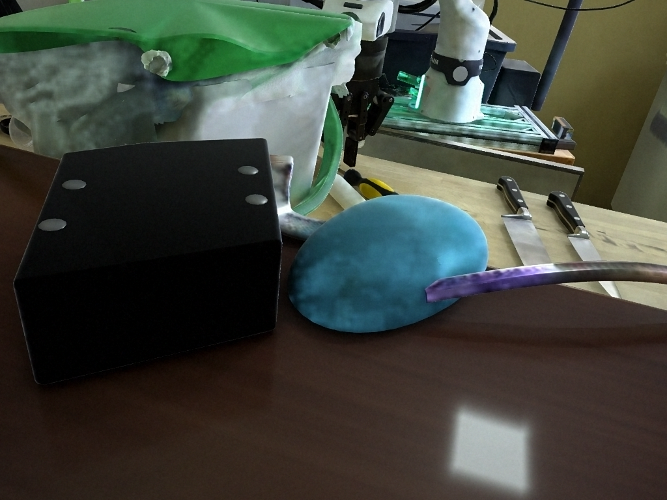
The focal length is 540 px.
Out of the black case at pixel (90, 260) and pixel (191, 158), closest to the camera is the black case at pixel (90, 260).
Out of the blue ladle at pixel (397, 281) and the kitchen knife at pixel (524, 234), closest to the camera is the blue ladle.
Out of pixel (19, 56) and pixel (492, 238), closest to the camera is pixel (19, 56).
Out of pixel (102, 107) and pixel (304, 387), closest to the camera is pixel (304, 387).
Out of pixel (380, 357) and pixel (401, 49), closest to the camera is pixel (380, 357).
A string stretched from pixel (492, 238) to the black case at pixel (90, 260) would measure 0.548 m.
